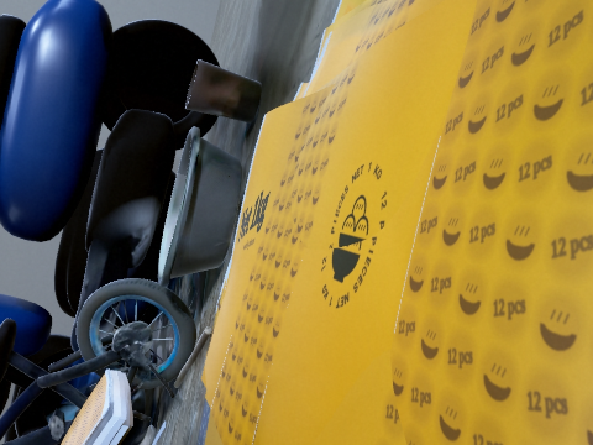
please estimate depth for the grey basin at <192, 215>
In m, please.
about 1.306 m
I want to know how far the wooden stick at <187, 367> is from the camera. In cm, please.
about 154.7 cm
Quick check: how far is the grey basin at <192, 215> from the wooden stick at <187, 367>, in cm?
about 46.6 cm
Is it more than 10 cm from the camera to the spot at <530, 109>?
yes
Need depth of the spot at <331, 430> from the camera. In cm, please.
about 39.6 cm
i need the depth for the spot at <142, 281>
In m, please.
about 1.564 m
